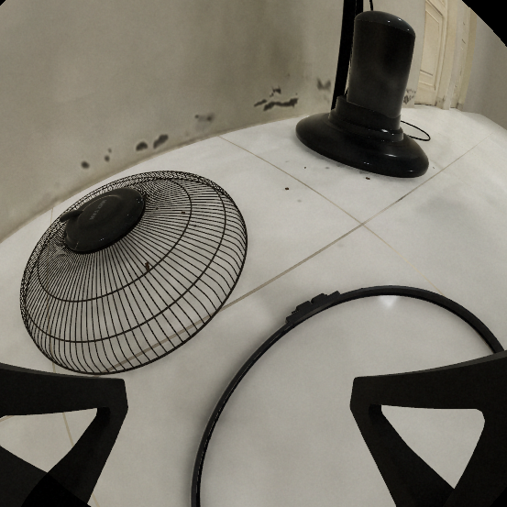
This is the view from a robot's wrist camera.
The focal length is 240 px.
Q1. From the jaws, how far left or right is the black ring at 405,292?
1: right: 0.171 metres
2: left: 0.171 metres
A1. 1

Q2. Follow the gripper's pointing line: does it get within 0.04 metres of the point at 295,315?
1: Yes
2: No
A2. 2

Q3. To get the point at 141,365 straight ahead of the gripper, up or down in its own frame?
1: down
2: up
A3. 1

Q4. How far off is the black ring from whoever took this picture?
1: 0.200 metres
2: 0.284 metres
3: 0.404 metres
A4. 1

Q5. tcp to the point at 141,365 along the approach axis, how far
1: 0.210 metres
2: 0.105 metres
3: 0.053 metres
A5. 2

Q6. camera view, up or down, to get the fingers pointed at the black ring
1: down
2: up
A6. 2

